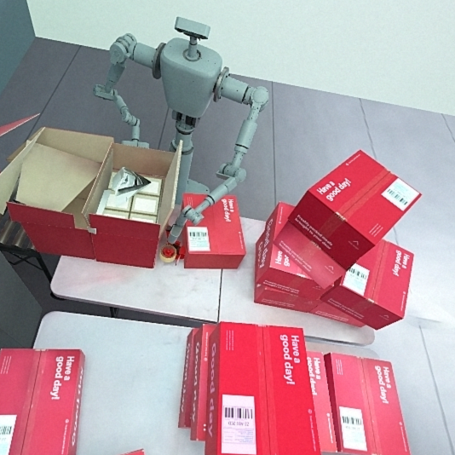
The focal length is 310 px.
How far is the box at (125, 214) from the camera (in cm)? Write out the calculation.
Physical size ≈ 61.5 cm
Edge pixels: (118, 264), (136, 146)
Size in the image = √((136 − 118)² + (264 − 146)²) = 119 px
Depth = focal length × physical size ÷ size in the image = 310 × 61.5 ÷ 119 = 160.2 cm
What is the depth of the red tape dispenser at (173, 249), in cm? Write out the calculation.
Physical size ≈ 13.3 cm
Edge pixels: (168, 262), (178, 241)
Size in the image = √((178 − 168)² + (262 − 241)²) = 23 px
Depth = focal length × physical size ÷ size in the image = 310 × 13.3 ÷ 23 = 179.3 cm
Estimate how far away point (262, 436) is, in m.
0.910
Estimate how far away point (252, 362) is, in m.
1.012
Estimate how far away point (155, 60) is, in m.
1.559
